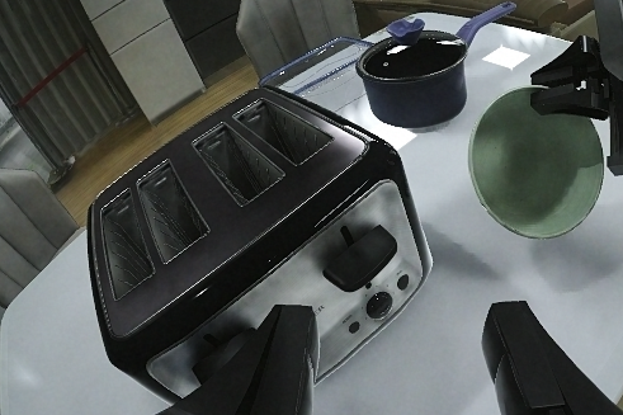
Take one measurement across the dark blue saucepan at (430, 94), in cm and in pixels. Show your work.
Physical size ≈ 14.9 cm
Edges: (366, 96), (466, 93)
Size in the image = √((466 − 366)² + (96 − 93)²) = 100 px
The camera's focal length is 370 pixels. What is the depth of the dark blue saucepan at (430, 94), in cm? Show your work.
Depth = focal length × physical size ÷ size in the image = 370 × 14.9 ÷ 100 = 55.1 cm
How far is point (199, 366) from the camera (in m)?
0.211
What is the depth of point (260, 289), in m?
0.218
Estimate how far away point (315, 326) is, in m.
0.108
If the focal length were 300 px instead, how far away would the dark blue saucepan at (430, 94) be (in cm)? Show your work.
Depth = focal length × physical size ÷ size in the image = 300 × 14.9 ÷ 100 = 44.7 cm
